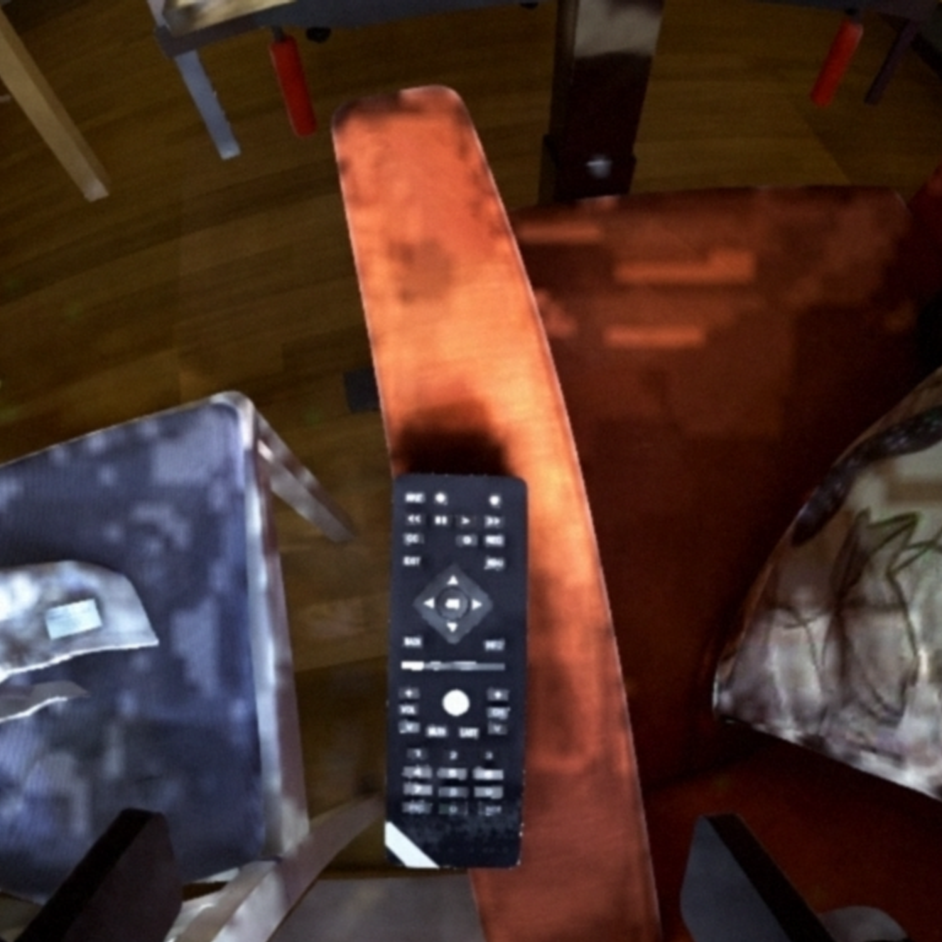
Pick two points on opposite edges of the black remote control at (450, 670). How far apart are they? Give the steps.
Actual size ≈ 5.3 cm
Edges: (388, 669), (526, 672)
Size in the image = sqrt((526 - 388)^2 + (672 - 669)^2) = 138 px
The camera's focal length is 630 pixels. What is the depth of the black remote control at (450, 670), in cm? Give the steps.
Distance from the camera = focal length * actual size / size in the image = 630 * 5.3 / 138 = 24.2 cm
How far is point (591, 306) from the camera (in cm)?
51.9
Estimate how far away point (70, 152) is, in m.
1.089
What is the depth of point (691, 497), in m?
0.463
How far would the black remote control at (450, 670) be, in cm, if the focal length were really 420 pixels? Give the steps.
Distance from the camera = focal length * actual size / size in the image = 420 * 5.3 / 138 = 16.1 cm
